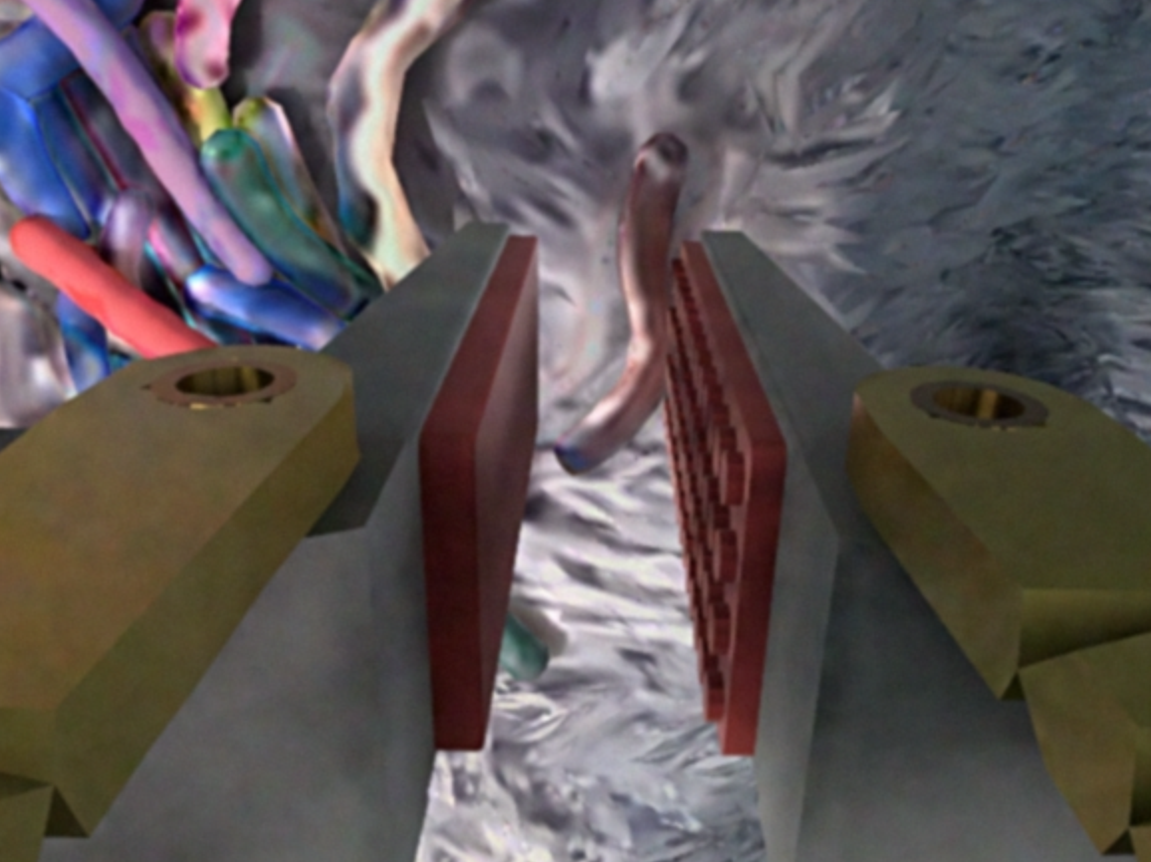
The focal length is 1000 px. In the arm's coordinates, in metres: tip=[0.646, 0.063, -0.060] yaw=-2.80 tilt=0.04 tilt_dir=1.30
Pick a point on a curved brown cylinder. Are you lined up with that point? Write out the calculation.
Curved brown cylinder: pixel (636, 393)
Spot straight below the gripper: (610, 251)
Error right in the picture ~ 0.004 m
Error up in the picture ~ -0.018 m
Picture right, in the arm's axes = (cos(yaw), sin(yaw)) = (cos(-2.80), sin(-2.80)) = (-0.942, -0.335)
Picture up, in the arm's axes = (-sin(yaw), cos(yaw)) = (0.335, -0.942)
Move = error right * picture right + error up * picture up = 0.004 * (-0.942, -0.335) + (-0.018) * (0.335, -0.942) = (-0.010, 0.016) m
Goal = tip + move = (0.646, 0.063) + (-0.010, 0.016) = (0.636, 0.079) m
Length of the move = sqrt((-0.010)**2 + 0.016**2) = 0.019 m
Lined up (within 0.02 m)? 0.019 < 0.02, so yes
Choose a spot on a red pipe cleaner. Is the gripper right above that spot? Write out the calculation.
Red pipe cleaner: pixel (156, 335)
Spot straight below the gripper: (610, 251)
Error right in the picture ~ -0.058 m
Error up in the picture ~ -0.008 m
Picture right, in the arm's axes = (cos(yaw), sin(yaw)) = (cos(-2.80), sin(-2.80)) = (-0.942, -0.335)
Picture up, in the arm's axes = (-sin(yaw), cos(yaw)) = (0.335, -0.942)
Move = error right * picture right + error up * picture up = -0.058 * (-0.942, -0.335) + (-0.008) * (0.335, -0.942) = (0.052, 0.027) m
Goal = tip + move = (0.646, 0.063) + (0.052, 0.027) = (0.698, 0.090) m
Length of the move = sqrt(0.052**2 + 0.027**2) = 0.059 m
Lined up (within 0.02 m)? 0.059 >= 0.02, so no
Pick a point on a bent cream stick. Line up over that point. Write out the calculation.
Bent cream stick: pixel (403, 30)
Spot straight below the gripper: (610, 251)
Error right in the picture ~ -0.025 m
Error up in the picture ~ 0.028 m
Picture right, in the arm's axes = (cos(yaw), sin(yaw)) = (cos(-2.80), sin(-2.80)) = (-0.942, -0.335)
Picture up, in the arm's axes = (-sin(yaw), cos(yaw)) = (0.335, -0.942)
Move = error right * picture right + error up * picture up = -0.025 * (-0.942, -0.335) + 0.028 * (0.335, -0.942) = (0.033, -0.018) m
Goal = tip + move = (0.646, 0.063) + (0.033, -0.018) = (0.679, 0.045) m
Length of the move = sqrt(0.033**2 + (-0.018)**2) = 0.038 m
Lined up to begin with (within 0.02 m)? 0.038 >= 0.02, so no
